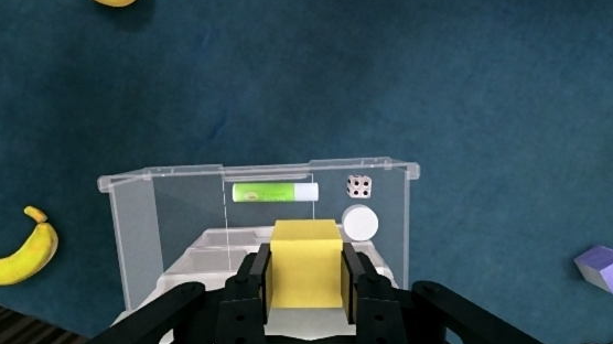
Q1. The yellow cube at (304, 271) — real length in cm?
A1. 4.6 centimetres end to end.

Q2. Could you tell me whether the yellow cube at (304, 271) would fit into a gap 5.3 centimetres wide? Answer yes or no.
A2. yes

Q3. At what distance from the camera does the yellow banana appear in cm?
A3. Estimated at 36.5 centimetres.

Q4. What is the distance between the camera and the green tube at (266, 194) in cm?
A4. Estimated at 22.9 centimetres.

